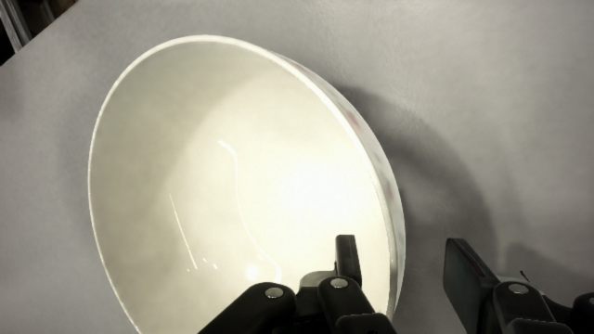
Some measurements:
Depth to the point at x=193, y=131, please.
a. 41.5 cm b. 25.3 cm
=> b
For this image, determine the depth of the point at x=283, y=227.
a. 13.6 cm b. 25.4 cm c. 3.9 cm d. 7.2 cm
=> b
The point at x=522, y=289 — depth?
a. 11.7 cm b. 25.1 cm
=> a
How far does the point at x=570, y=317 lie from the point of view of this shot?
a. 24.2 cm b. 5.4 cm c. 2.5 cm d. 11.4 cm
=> d
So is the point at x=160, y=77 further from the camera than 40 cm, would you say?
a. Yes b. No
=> b
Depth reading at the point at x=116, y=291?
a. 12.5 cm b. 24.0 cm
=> b
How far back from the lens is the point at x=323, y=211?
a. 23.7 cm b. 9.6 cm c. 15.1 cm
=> a
